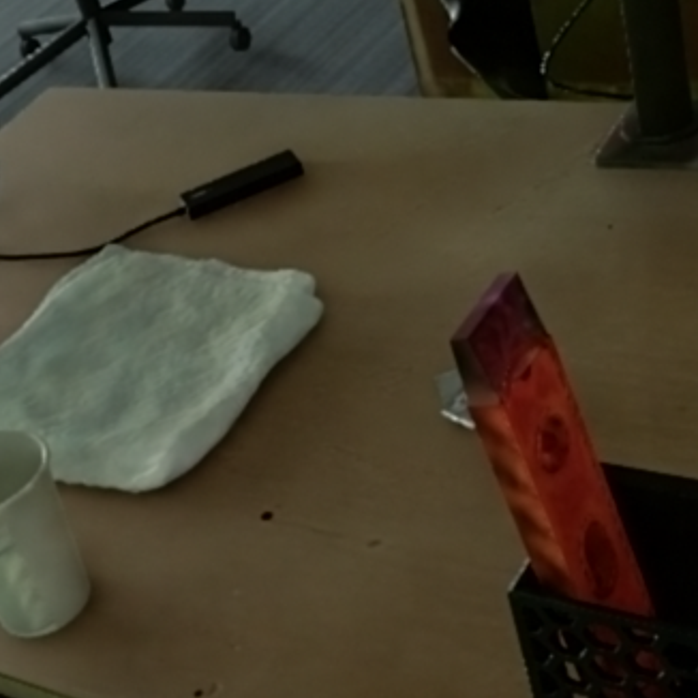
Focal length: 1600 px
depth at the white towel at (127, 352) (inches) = 41
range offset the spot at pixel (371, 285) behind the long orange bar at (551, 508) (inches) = 18
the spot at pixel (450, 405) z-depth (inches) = 37
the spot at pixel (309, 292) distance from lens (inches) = 41
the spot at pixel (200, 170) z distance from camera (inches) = 49
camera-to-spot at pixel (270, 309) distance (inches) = 40
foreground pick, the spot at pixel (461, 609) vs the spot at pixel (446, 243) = spot at pixel (461, 609)
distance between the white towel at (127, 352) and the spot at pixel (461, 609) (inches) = 13
